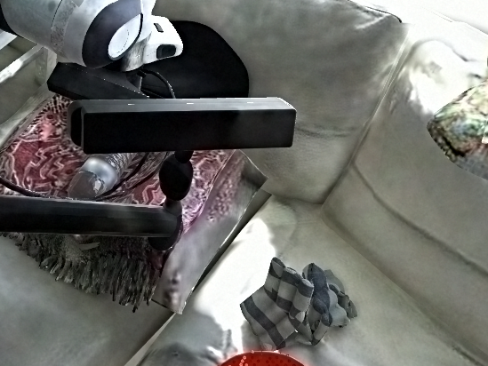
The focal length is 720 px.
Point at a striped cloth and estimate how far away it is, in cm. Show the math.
Location: (292, 297)
Opposite edges: (270, 262), (318, 342)
Apparent size = √((318 - 270)² + (342 - 262)²) = 93 px
Actual size ≈ 14.9 cm
Depth = focal length × actual size / apparent size = 720 × 14.9 / 93 = 115.4 cm
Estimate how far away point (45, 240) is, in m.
1.166
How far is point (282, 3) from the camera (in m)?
1.163
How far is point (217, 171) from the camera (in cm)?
118.8
